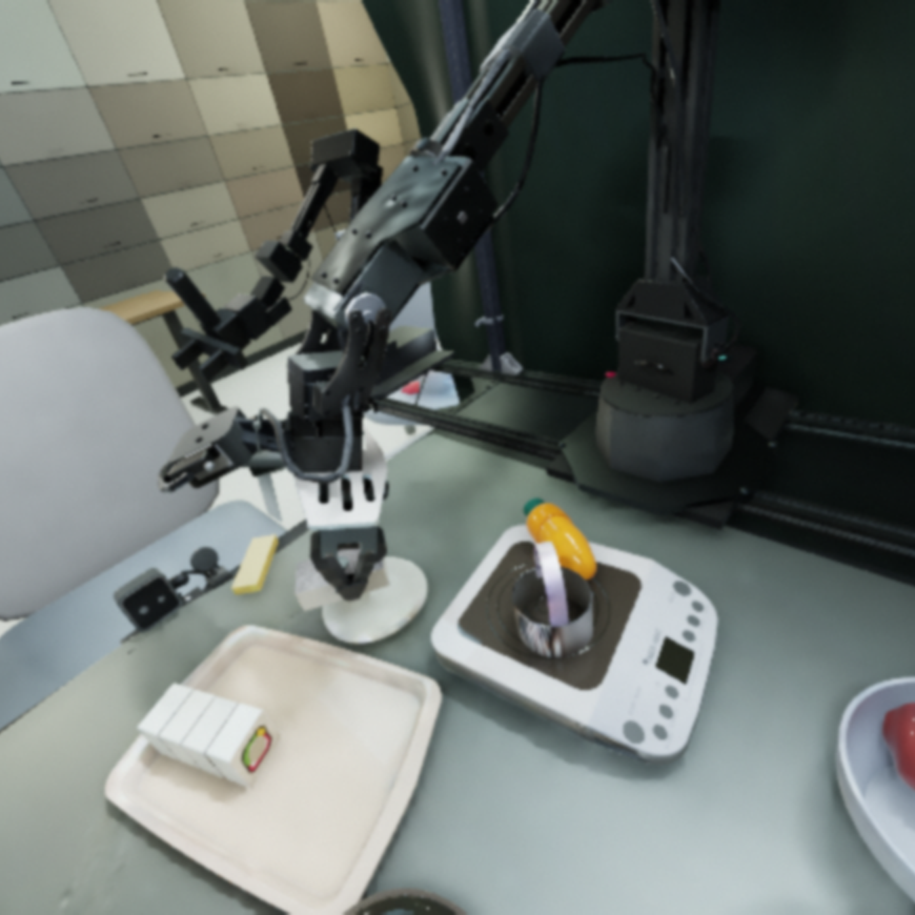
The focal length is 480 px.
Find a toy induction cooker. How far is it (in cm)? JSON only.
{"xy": [656, 637], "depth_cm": 34.2}
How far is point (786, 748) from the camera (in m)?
0.29
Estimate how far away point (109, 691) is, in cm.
43.3
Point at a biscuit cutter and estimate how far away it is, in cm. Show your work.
Position in the image: (540, 641)
Edge pixels: (552, 543), (552, 657)
Apparent size = 657 - 543 = 114 px
True size ≈ 8.2 cm
Distance from the camera = focal length · true size / apparent size = 480 · 8.2 / 114 = 34.5 cm
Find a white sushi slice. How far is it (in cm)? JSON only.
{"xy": [174, 698], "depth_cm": 36.4}
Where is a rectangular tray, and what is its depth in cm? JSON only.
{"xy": [372, 732], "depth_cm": 35.1}
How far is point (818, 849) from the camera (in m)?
0.25
